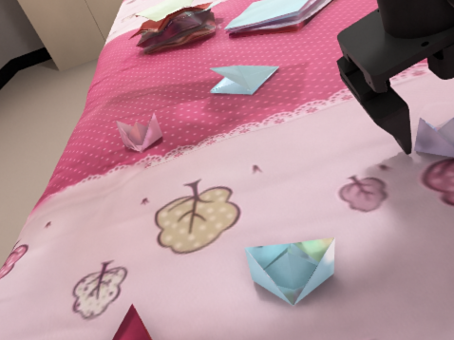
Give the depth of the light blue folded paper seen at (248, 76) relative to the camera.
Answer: Estimated at 498 mm.
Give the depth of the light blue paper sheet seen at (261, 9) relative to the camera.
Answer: Estimated at 678 mm.
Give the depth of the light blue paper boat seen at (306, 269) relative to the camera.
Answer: Estimated at 220 mm.
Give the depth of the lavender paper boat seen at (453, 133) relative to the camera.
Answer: Estimated at 274 mm.
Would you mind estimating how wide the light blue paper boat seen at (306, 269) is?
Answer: Close to 51 mm.
